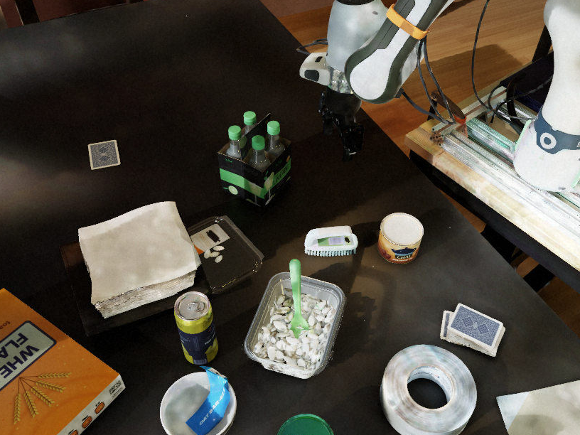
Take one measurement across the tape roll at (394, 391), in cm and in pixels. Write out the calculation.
Real size: about 15.3 cm
Edge pixels: (383, 372), (471, 416)
Apparent size = sqrt((471 - 383)^2 + (416 - 372)^2) = 98 px
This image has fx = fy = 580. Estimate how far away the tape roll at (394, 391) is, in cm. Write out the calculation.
Depth = focal length * real size / apparent size = 580 * 15.3 / 98 = 90.6 cm
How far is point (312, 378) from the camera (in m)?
1.00
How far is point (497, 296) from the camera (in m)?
1.15
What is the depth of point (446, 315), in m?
1.10
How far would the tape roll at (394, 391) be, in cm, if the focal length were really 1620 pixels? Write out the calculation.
Depth = focal length * real size / apparent size = 1620 * 15.3 / 98 = 252.9 cm
